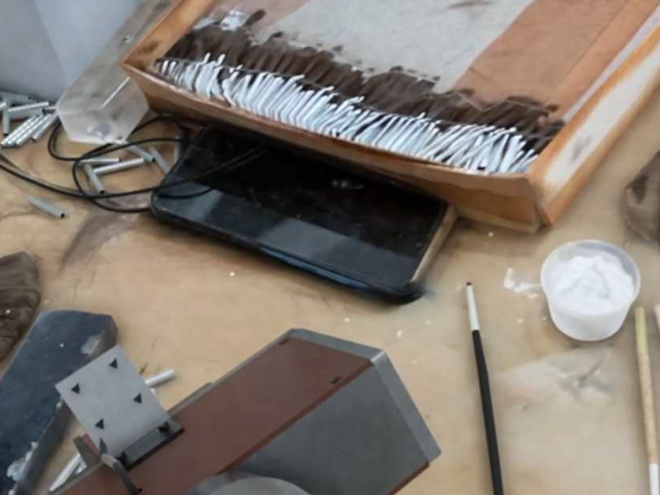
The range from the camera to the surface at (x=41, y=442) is 20.6 inches.
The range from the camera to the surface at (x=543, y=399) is 20.4 inches.
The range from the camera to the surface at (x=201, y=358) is 22.2 inches.
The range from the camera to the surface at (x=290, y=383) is 14.1 inches.
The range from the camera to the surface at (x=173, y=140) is 26.4 inches.
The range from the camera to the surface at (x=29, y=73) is 28.0 inches.
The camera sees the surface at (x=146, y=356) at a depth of 22.4 inches.
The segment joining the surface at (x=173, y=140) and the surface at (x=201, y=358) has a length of 6.7 inches.
